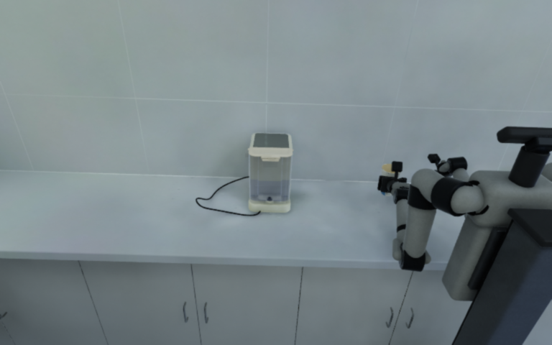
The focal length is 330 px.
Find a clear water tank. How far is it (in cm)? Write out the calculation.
Position in the image: (272, 165)
Opposite edges: (270, 147), (270, 201)
Size in the image = 201 − 147 = 54 px
Actual size ≈ 24.3 cm
Depth = focal length × actual size ÷ size in the image = 330 × 24.3 ÷ 54 = 148.5 cm
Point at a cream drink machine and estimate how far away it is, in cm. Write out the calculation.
Position in the image: (256, 141)
Opposite edges: (250, 139), (291, 141)
Size in the image = √((291 − 250)² + (141 − 139)²) = 41 px
Actual size ≈ 18.2 cm
Depth = focal length × actual size ÷ size in the image = 330 × 18.2 ÷ 41 = 146.5 cm
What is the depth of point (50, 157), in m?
1.683
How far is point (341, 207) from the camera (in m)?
1.533
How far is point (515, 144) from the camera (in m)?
1.636
